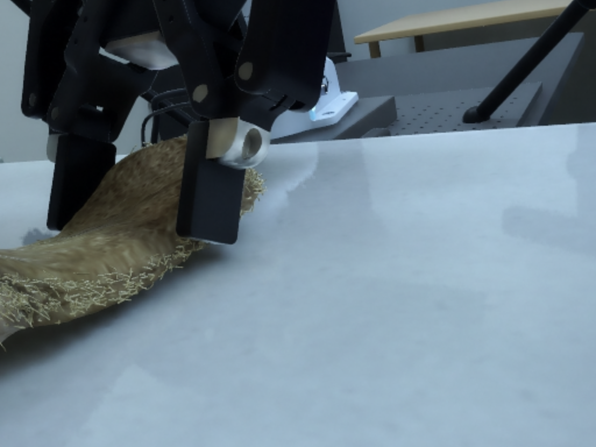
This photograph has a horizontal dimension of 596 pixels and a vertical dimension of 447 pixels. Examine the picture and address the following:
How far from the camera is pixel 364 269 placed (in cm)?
18.3

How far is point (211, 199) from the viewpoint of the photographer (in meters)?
0.205

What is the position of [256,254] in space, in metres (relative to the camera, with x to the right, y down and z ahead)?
(-0.013, 0.010, 0.210)

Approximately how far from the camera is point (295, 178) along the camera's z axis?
0.931 feet

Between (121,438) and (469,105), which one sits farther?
(469,105)

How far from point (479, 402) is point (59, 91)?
19.8 cm

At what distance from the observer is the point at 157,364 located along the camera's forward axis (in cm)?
15.7

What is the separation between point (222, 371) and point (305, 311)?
2.9 centimetres

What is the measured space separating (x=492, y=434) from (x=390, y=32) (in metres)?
2.079

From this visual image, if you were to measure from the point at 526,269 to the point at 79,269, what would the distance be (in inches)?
4.71

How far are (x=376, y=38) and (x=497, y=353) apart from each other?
2.072 metres

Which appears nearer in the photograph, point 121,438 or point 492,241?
point 121,438

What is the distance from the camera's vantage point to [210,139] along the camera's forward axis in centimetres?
20.1

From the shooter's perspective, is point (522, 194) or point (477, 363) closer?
point (477, 363)

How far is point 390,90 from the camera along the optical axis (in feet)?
3.938

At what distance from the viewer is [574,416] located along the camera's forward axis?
0.363 feet

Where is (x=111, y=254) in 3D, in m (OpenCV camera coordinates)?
(-0.054, 0.009, 0.189)

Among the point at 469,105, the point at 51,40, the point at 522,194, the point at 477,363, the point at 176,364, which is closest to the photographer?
the point at 477,363

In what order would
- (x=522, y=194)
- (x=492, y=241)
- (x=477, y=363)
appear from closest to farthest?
(x=477, y=363), (x=492, y=241), (x=522, y=194)

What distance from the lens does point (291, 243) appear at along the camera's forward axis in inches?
8.37

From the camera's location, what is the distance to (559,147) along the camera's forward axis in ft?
0.825

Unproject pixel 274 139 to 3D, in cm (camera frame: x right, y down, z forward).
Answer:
(-2.8, -10.2, 77.1)
